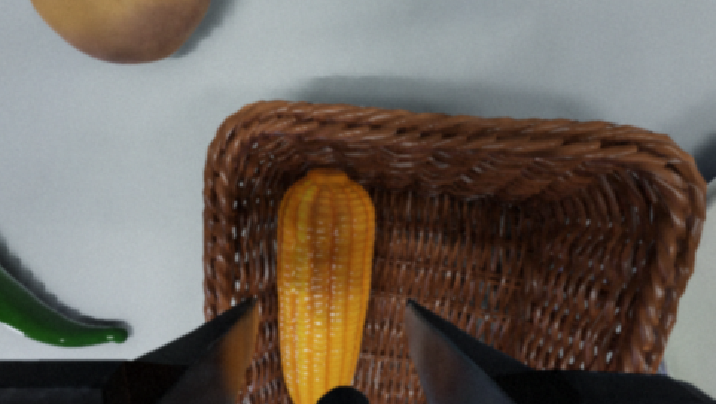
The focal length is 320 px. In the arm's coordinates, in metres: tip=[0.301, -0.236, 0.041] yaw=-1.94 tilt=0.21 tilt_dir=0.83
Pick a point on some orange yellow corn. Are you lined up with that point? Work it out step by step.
Orange yellow corn: at (325, 230)
Spot straight below the gripper: (339, 296)
Offset right in the picture ~ -0.007 m
Offset up in the picture ~ 0.031 m
Picture right, in the arm's axes = (cos(yaw), sin(yaw)) = (cos(-1.94), sin(-1.94)) = (-0.361, -0.933)
Picture up, in the arm's axes = (-sin(yaw), cos(yaw)) = (0.933, -0.361)
Move = offset right * picture right + offset up * picture up = -0.007 * (-0.361, -0.933) + 0.031 * (0.933, -0.361) = (0.031, -0.005) m
Target = tip + move = (0.301, -0.236) + (0.031, -0.005) = (0.332, -0.241) m
Length of the move = sqrt(0.031**2 + (-0.005)**2) = 0.031 m
Lined up (within 0.02 m)? 0.031 >= 0.02, so no
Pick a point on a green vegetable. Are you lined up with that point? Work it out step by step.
Green vegetable: at (6, 300)
Spot straight below the gripper: (339, 296)
Offset right in the picture ~ -0.249 m
Offset up in the picture ~ -0.049 m
Picture right, in the arm's axes = (cos(yaw), sin(yaw)) = (cos(-1.94), sin(-1.94)) = (-0.361, -0.933)
Picture up, in the arm's axes = (-sin(yaw), cos(yaw)) = (0.933, -0.361)
Move = offset right * picture right + offset up * picture up = -0.249 * (-0.361, -0.933) + (-0.049) * (0.933, -0.361) = (0.044, 0.250) m
Target = tip + move = (0.301, -0.236) + (0.044, 0.250) = (0.345, 0.014) m
Length of the move = sqrt(0.044**2 + 0.250**2) = 0.254 m
Lined up (within 0.02 m)? 0.254 >= 0.02, so no
